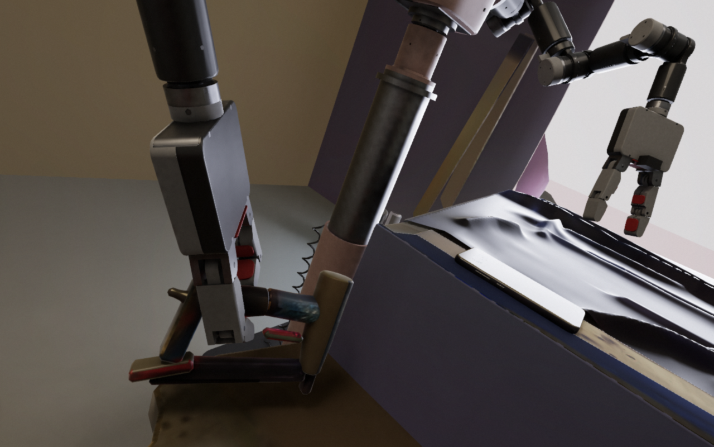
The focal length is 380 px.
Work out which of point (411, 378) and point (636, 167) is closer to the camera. point (411, 378)
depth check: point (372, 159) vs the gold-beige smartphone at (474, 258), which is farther point (372, 159)
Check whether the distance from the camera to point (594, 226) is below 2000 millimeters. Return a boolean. true
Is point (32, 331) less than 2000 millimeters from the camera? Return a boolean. true
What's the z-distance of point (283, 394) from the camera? 522 millimeters
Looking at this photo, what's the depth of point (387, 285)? 544 millimeters
